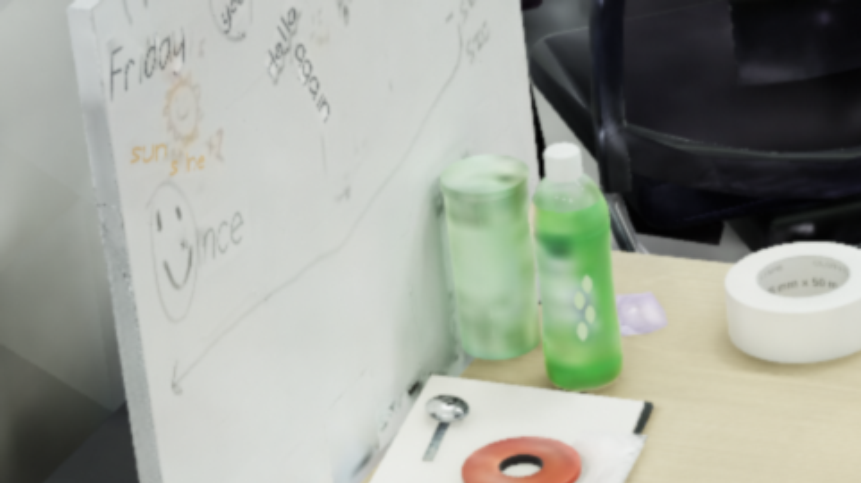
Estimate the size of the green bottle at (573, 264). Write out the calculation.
Actual size ≈ 21.3 cm
Opposite edges: (560, 143), (587, 389)
Size in pixels = √((587 − 560)² + (389 − 143)²) = 247 px
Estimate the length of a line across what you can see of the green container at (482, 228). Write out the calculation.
Actual size ≈ 17.3 cm
Opposite edges: (482, 155), (498, 359)
Size in pixels = √((498 − 482)² + (359 − 155)²) = 205 px
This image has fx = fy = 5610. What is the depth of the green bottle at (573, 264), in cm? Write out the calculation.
Depth = focal length × actual size / size in pixels = 5610 × 21.3 / 247 = 483.8 cm
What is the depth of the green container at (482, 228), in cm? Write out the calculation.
Depth = focal length × actual size / size in pixels = 5610 × 17.3 / 205 = 473.4 cm
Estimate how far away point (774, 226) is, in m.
5.86
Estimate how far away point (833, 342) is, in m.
4.72
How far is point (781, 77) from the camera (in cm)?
572.5
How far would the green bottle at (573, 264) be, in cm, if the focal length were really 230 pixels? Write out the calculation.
Depth = focal length × actual size / size in pixels = 230 × 21.3 / 247 = 19.8 cm
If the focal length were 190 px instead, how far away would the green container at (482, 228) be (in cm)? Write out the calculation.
Depth = focal length × actual size / size in pixels = 190 × 17.3 / 205 = 16.0 cm
